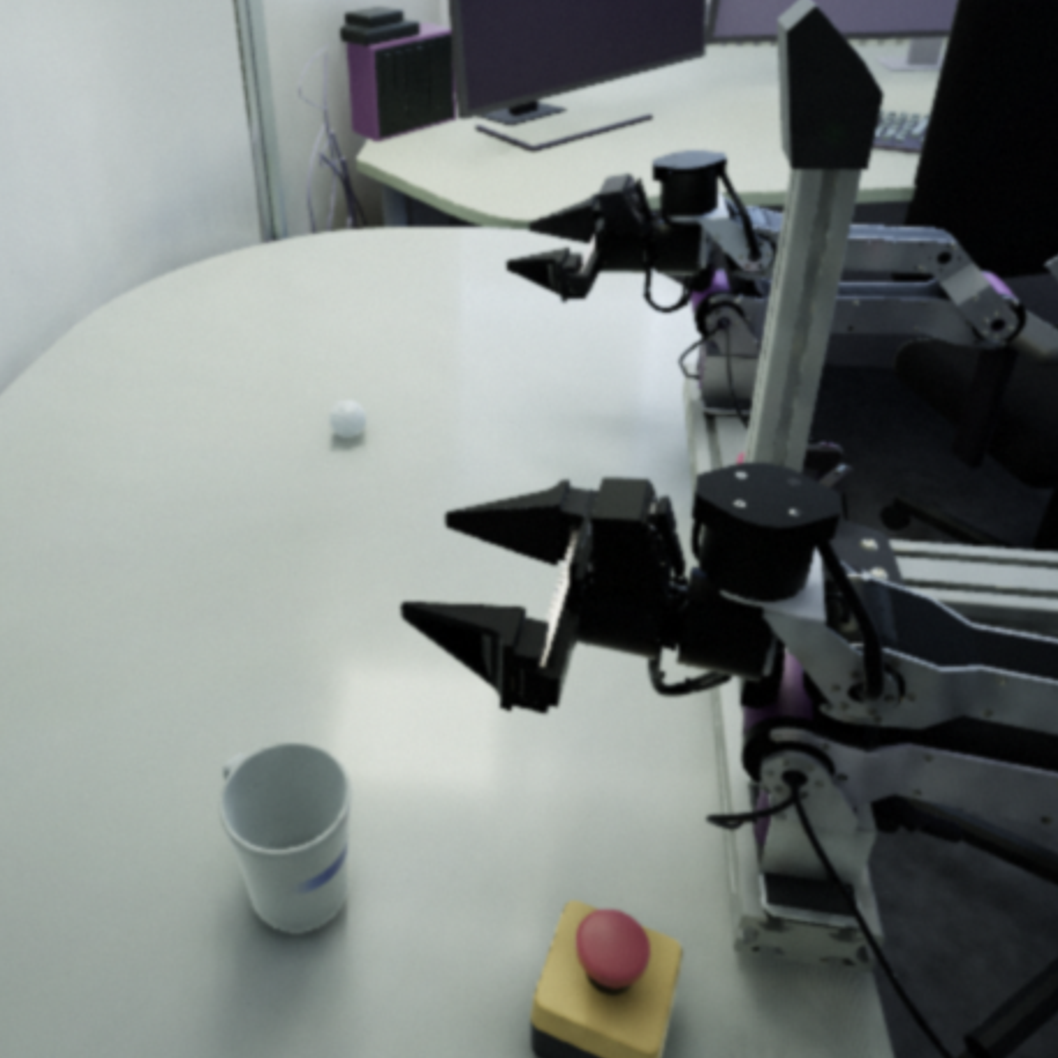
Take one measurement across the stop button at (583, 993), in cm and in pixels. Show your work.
Physical span ≈ 7.3 cm
Edge pixels: (537, 982), (670, 1014)
Span in the image = √((670 − 537)² + (1014 − 982)²) = 137 px
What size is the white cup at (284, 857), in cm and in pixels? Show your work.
Physical span ≈ 11.9 cm
Edge pixels: (284, 740), (284, 930)
Span in the image = 930 − 740 = 190 px
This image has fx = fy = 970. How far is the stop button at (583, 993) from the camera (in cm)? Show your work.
Distance from the camera = focal length × physical span / span in the image = 970 × 7.3 / 137 = 51.7 cm
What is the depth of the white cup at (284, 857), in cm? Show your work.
Distance from the camera = focal length × physical span / span in the image = 970 × 11.9 / 190 = 60.8 cm
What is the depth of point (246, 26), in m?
1.56
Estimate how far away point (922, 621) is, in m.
0.52
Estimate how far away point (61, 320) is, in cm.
144.5
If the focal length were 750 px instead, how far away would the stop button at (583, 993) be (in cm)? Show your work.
Distance from the camera = focal length × physical span / span in the image = 750 × 7.3 / 137 = 40.0 cm
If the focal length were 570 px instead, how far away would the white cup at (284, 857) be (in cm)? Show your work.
Distance from the camera = focal length × physical span / span in the image = 570 × 11.9 / 190 = 35.7 cm
